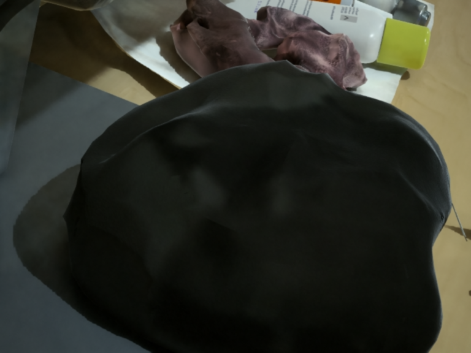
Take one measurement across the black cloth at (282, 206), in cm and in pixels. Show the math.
Real size ≈ 13.4 cm
Edge pixels: (68, 206), (453, 206)
Size in pixels = 453 − 68 = 385 px
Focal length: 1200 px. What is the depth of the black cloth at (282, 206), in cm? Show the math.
Distance = focal length × real size ÷ size in pixels = 1200 × 13.4 ÷ 385 = 41.8 cm
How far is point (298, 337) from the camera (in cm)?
37.0
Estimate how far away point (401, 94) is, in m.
0.640
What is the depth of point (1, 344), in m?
0.370
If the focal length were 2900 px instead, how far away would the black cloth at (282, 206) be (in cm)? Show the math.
Distance = focal length × real size ÷ size in pixels = 2900 × 13.4 ÷ 385 = 100.9 cm
